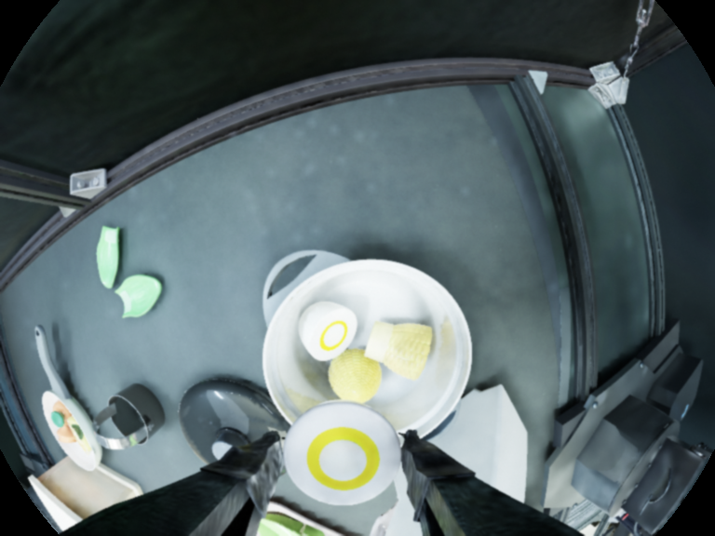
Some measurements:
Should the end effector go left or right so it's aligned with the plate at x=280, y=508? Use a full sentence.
To bring the tool in line with the plate at x=280, y=508, nudge it left.

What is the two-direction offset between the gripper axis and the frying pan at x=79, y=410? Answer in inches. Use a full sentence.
In the gripper's frame, pointing the fingers straight at the frying pan at x=79, y=410 calls for a shift of 12.7 in left and 5.1 in down.

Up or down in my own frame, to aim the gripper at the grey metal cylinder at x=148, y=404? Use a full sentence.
To aim directly at the grey metal cylinder at x=148, y=404, the end effector must shift, in its own frame, down.

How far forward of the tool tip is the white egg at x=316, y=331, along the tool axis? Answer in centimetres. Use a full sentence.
Along the gripper's pointing direction, the white egg at x=316, y=331 lies ahead of the fingertips by 8.0 cm.

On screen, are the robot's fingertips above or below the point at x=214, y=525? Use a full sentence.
The robot's fingertips appear above the point at x=214, y=525 in the image.

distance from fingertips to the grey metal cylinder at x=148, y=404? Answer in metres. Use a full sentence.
The straight-line distance between the gripper tips and the grey metal cylinder at x=148, y=404 is 0.220 m.

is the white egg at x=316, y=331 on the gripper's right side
Nope

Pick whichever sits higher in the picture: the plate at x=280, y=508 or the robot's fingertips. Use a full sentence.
The robot's fingertips are higher in the picture.

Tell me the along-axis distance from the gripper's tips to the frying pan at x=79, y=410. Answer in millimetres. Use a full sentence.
The forward offset of the frying pan at x=79, y=410 from the gripper's fingertips along the gripper's axis is 65 mm.

